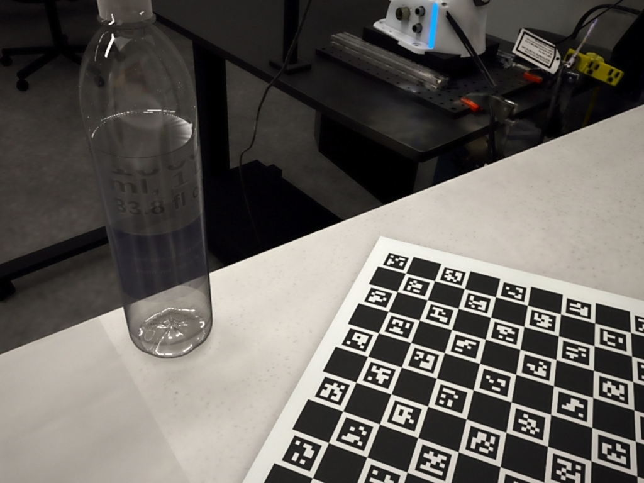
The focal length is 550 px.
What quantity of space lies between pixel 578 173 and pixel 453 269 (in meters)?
0.32

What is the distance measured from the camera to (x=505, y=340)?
492 mm

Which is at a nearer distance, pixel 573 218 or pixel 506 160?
pixel 573 218

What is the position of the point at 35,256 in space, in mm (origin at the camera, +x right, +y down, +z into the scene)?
(-876, 47, 1690)

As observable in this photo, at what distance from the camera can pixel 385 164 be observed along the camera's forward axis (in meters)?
2.13

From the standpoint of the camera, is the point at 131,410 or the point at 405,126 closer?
the point at 131,410

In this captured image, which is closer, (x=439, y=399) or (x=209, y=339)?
(x=439, y=399)

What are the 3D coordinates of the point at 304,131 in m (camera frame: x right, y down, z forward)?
(-0.084, -0.533, 2.670)

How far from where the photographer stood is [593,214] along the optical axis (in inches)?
27.28

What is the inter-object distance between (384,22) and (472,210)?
589mm

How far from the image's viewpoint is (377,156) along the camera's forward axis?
2.16 metres

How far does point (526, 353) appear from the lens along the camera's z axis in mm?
480

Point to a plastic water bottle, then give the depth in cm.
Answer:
[151, 218], 37.2 cm

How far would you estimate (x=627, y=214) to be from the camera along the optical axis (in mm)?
698

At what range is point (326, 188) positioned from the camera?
228.2cm

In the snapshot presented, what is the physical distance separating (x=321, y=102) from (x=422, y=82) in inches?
7.68

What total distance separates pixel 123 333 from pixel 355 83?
682mm

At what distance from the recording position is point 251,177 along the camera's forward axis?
1.96 metres
